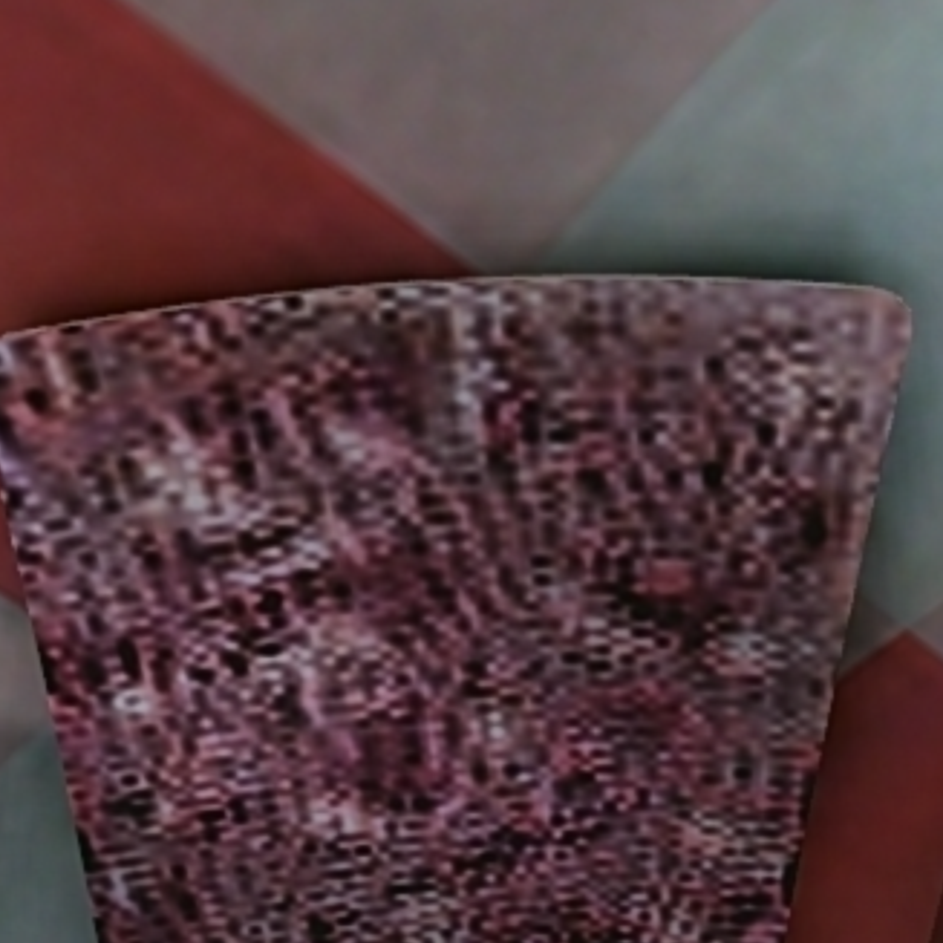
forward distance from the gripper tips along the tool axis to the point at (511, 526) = 0.7 centimetres
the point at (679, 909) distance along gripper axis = 0.7 centimetres
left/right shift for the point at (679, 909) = Right by 1.8 centimetres
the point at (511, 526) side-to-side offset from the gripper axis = Right by 0.4 centimetres
